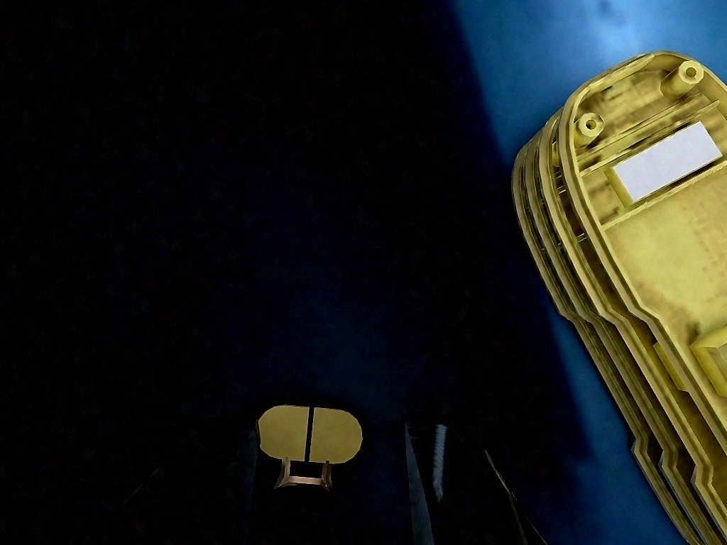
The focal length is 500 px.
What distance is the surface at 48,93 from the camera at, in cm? 10.2 cm
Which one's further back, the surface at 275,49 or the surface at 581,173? The surface at 275,49
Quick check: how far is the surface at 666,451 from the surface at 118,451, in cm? 10.3 cm
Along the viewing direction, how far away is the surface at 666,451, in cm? 8.9 cm
